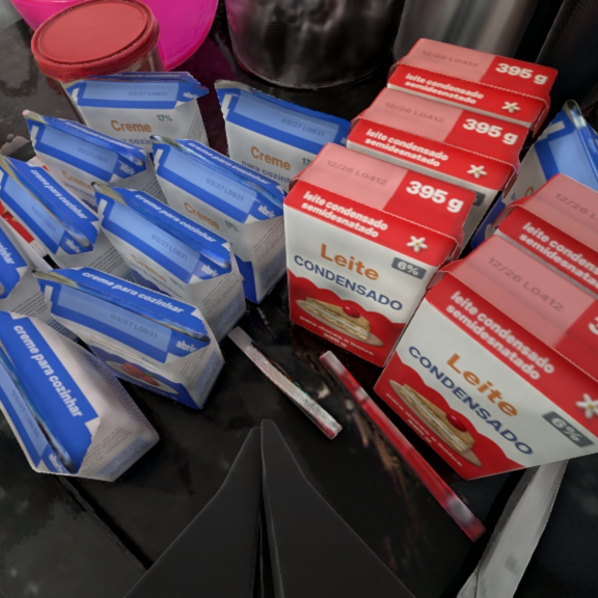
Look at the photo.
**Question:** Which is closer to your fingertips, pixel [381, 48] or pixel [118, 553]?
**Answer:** pixel [118, 553]

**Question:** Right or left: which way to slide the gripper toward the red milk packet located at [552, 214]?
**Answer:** right

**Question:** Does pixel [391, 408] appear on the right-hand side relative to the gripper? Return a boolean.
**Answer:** True

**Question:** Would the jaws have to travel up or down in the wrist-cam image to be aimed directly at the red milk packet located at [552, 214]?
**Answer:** up

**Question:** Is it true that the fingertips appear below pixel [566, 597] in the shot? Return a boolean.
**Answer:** False

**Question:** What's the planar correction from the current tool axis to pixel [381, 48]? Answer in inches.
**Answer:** 4.1 to the right / 5.6 up

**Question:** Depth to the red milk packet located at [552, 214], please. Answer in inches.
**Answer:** 5.7

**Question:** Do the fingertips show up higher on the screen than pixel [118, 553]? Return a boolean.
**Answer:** True

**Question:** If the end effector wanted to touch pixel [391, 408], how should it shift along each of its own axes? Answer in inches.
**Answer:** 2.9 to the right / 2.7 down / 3.9 forward

